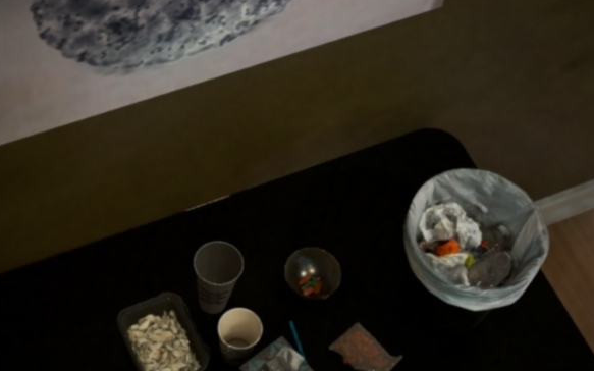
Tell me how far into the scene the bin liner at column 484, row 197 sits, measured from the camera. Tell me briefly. Approximately 2.65 m.
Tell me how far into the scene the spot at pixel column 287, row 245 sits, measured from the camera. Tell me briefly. Approximately 2.79 m.
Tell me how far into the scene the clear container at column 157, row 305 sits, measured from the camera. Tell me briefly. Approximately 2.63 m.
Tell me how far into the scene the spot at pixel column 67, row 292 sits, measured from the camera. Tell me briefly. Approximately 2.67 m.
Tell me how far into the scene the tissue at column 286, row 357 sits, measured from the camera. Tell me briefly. Approximately 2.50 m.
